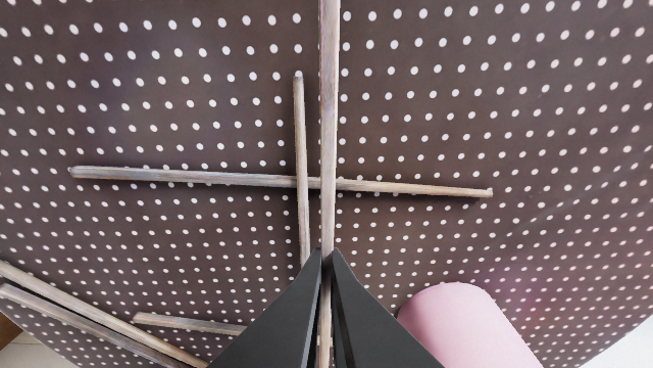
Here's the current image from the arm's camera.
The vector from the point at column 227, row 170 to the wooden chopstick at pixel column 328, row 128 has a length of 3.5 in.
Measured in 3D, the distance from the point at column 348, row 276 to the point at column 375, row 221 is 3.3 in.
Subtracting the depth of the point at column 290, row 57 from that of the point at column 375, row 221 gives 1.7 in.
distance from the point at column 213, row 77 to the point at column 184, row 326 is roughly 8.0 in
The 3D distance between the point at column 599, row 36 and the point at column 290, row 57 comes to 6.0 in.
